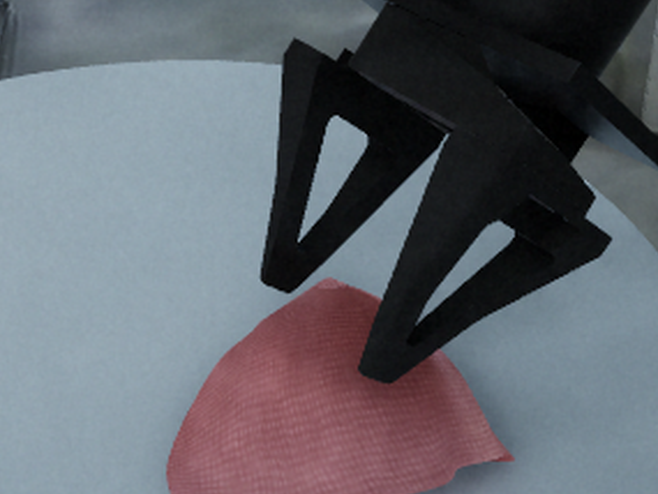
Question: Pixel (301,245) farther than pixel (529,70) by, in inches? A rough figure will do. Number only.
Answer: 3

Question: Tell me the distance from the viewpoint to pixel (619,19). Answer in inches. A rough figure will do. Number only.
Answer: 11

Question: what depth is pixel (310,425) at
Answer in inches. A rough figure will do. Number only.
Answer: 12

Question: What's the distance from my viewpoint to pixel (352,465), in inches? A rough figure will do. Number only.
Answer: 11

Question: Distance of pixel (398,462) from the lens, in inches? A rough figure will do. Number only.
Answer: 11

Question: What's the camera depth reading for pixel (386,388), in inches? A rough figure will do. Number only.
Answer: 12

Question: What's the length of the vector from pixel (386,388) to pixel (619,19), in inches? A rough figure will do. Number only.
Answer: 5

